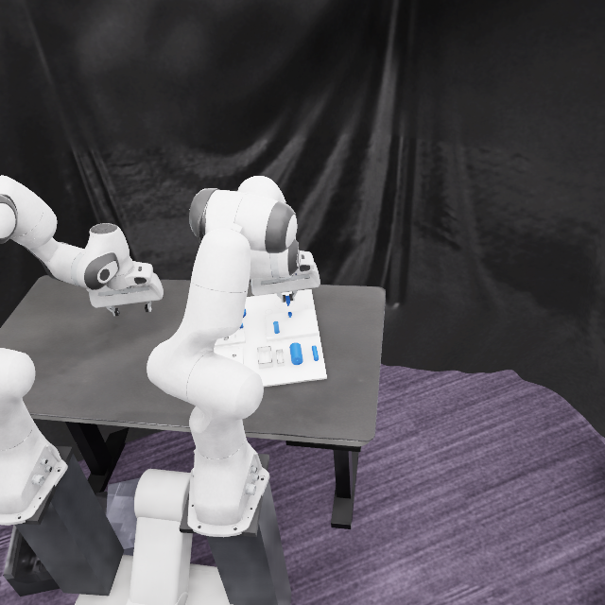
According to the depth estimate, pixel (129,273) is 5.5ft from the camera.
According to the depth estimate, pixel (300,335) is 5.8ft from the camera.
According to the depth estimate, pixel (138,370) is 5.7ft from the camera.
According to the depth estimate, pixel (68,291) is 6.7ft from the camera.
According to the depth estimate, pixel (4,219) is 3.9ft from the camera.
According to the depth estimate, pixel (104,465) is 7.7ft from the camera.
